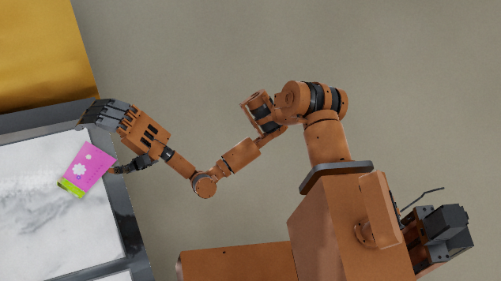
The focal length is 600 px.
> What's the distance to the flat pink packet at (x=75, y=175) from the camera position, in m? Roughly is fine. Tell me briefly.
2.2 m, roughly.
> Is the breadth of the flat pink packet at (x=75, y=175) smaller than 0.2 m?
Yes
